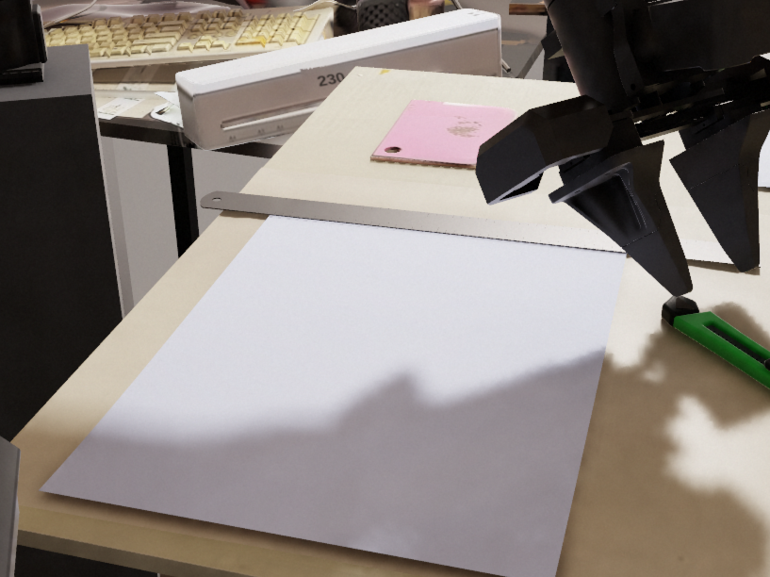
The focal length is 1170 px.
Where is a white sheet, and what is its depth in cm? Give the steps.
Location: (290, 405)
Endpoints: (166, 341), (589, 419)
Size in the image = sqrt((589 - 166)^2 + (419 - 341)^2) = 430 px
Physical size: about 21.4 cm
Distance = focal length * physical size / size in the image = 1170 * 21.4 / 430 = 58.2 cm
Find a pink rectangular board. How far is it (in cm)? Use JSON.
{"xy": [419, 134], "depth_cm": 83.0}
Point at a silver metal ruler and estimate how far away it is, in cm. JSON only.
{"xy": [522, 235], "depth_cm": 68.7}
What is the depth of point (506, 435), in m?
0.52
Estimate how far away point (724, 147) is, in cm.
58.0
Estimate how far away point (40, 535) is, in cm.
47.5
